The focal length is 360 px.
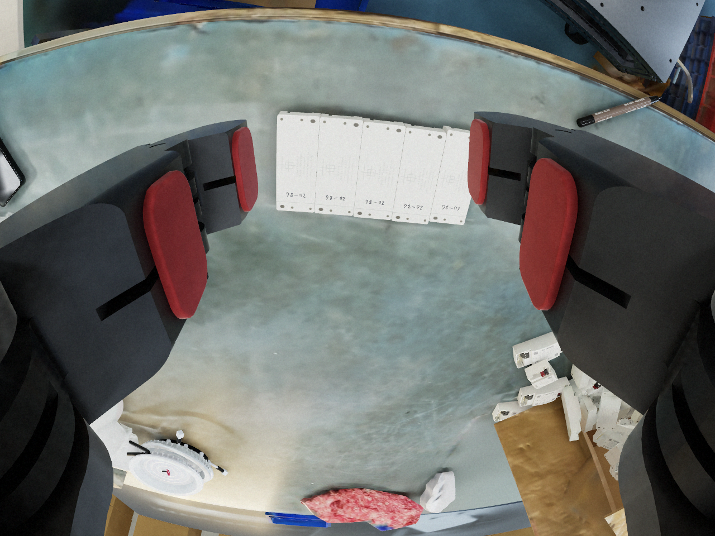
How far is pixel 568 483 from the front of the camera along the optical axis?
1.399 feet

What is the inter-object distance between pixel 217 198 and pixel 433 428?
0.616 metres

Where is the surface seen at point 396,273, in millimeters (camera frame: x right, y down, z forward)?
(44, 6, 407)

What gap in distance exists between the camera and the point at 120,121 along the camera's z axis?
0.292 metres

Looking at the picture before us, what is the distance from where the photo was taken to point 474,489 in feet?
2.775

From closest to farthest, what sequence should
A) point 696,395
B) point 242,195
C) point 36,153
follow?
point 696,395
point 242,195
point 36,153

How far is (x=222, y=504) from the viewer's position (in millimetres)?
926

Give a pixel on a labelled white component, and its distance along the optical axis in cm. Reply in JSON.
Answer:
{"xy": [419, 162], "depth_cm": 30.8}

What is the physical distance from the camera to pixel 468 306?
439 mm

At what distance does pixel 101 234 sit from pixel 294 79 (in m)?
0.281

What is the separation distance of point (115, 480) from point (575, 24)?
1.755 metres

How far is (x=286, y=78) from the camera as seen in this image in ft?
0.930

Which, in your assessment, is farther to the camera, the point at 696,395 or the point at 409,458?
the point at 409,458

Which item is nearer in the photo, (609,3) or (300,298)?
(300,298)

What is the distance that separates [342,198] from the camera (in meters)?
0.327

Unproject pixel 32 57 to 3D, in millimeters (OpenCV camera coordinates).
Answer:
(-361, -233, 232)

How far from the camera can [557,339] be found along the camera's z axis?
71 mm

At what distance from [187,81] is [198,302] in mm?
288
